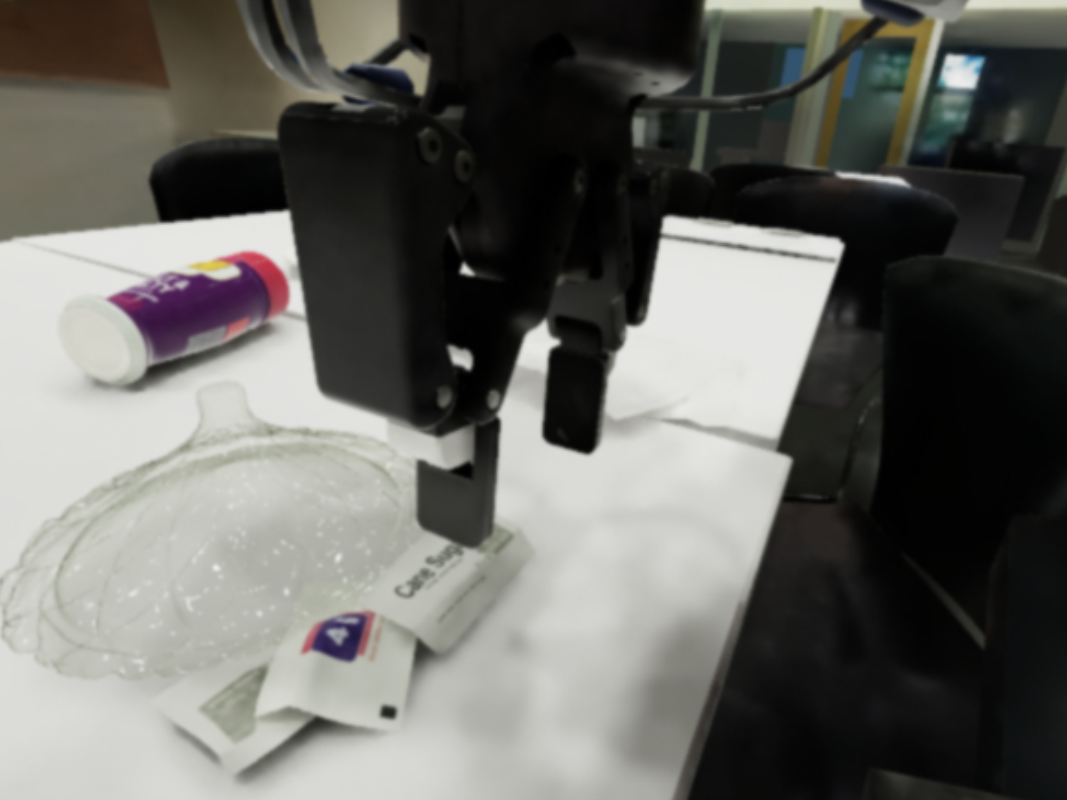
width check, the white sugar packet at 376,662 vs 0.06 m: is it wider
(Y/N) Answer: N
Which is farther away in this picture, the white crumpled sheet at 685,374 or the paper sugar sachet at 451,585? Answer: white crumpled sheet
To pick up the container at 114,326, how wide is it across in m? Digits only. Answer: 0.047
